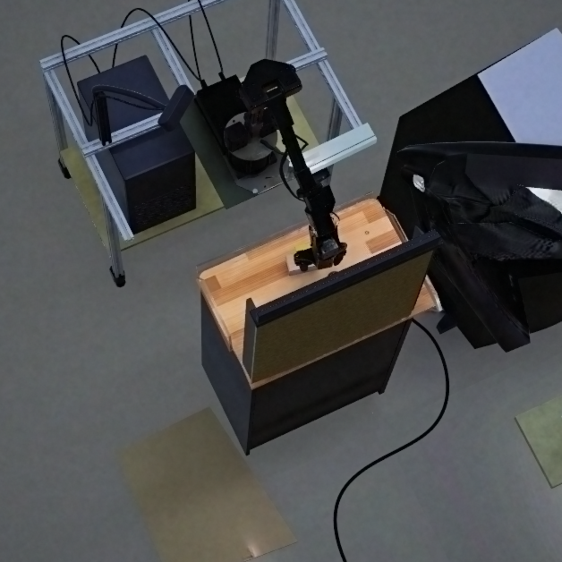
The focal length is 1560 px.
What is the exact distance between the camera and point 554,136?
10.633ft

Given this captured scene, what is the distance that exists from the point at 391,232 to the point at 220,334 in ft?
1.294

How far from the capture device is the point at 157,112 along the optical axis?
127.62 inches

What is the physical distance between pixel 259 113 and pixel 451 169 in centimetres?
46.3

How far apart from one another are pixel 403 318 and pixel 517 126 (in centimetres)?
51.4

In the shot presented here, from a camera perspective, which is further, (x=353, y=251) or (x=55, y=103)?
(x=55, y=103)

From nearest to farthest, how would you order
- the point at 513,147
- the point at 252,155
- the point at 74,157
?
the point at 252,155 → the point at 513,147 → the point at 74,157

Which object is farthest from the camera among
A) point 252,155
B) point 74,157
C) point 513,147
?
point 74,157

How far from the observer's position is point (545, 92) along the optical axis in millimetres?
3276

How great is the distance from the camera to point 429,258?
2.749m

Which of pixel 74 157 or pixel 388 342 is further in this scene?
pixel 74 157

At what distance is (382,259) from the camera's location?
2.647 metres

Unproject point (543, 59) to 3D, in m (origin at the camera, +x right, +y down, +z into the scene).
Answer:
(0.556, -0.469, 3.304)

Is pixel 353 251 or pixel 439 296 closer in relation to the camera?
pixel 353 251

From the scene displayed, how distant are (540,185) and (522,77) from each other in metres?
0.278

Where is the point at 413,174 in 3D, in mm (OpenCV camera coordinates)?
(272, -219, 3197)

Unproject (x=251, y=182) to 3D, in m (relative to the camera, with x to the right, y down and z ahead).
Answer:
(-0.059, -0.195, 3.086)

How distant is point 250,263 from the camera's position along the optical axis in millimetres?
3061

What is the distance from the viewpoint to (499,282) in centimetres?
315.3

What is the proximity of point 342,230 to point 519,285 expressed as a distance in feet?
1.397

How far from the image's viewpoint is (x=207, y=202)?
3.502 m

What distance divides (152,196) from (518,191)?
77.2cm

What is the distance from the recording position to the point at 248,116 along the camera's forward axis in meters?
2.934
